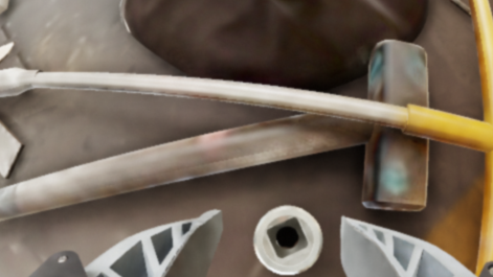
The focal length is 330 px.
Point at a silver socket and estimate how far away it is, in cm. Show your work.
Pixel: (271, 260)
Endpoints: (253, 240), (322, 240)
Span in the image = 322 - 253 = 69 px
Physical span ≈ 2.3 cm
Depth = focal length · physical span / span in the image = 330 · 2.3 / 69 = 11.0 cm
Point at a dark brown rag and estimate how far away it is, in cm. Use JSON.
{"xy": [286, 24], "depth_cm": 13.4}
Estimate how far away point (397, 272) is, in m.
0.07
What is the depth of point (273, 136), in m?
0.14
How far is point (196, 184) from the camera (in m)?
0.15
